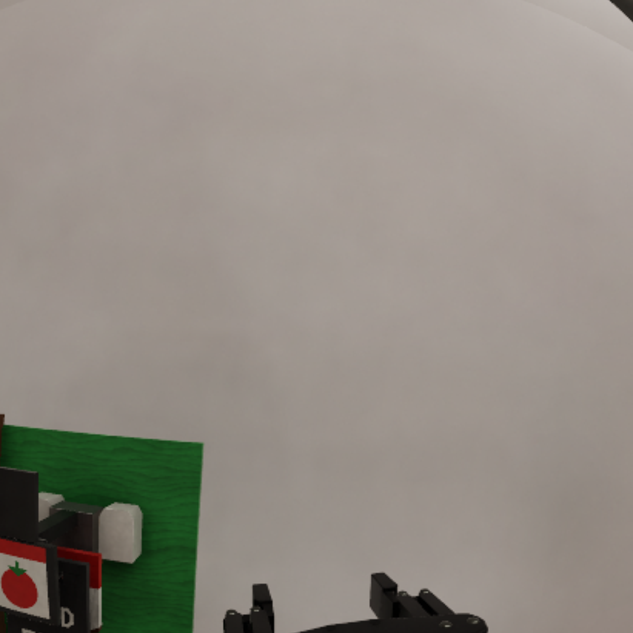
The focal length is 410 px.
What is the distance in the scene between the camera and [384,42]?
0.591 m

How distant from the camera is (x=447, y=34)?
0.620 meters

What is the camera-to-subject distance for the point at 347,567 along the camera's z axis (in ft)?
1.239

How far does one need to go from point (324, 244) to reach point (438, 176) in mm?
191

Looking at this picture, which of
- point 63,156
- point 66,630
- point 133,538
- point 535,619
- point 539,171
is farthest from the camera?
point 539,171

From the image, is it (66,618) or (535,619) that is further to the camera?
(535,619)

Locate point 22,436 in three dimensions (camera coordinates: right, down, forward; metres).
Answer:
(-0.184, 0.071, 0.205)

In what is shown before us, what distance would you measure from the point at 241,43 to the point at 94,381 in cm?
55.4

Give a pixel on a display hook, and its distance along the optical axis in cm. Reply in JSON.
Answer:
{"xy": [19, 558], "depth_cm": 11.7}

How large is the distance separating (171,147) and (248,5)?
36.4 cm

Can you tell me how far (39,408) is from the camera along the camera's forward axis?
389 millimetres

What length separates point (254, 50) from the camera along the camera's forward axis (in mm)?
562

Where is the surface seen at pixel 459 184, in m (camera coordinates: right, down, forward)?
(0.193, -0.178, 0.517)

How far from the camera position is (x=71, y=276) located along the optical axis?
1.430 ft

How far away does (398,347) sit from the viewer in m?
0.447

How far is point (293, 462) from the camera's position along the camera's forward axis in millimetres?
403

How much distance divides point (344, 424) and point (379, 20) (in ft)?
2.205

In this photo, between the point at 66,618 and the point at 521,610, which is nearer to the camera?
the point at 66,618
